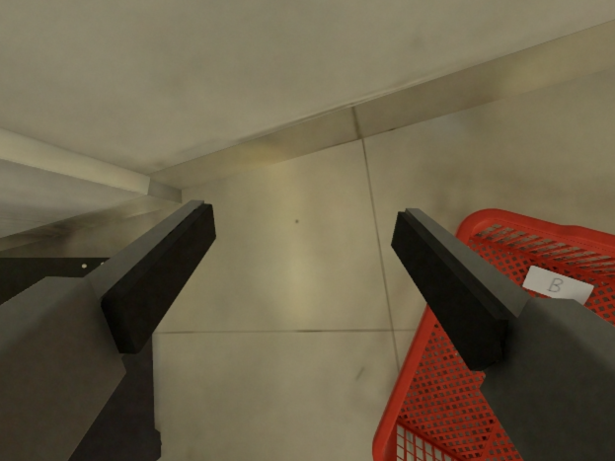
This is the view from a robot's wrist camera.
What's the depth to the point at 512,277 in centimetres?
35.7
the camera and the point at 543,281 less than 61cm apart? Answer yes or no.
Yes.
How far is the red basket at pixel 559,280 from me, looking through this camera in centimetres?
33.9
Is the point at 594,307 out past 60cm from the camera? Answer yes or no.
No.
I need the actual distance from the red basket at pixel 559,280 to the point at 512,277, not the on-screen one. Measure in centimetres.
4.6
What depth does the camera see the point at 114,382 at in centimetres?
4.1
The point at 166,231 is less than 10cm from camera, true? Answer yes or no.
Yes.
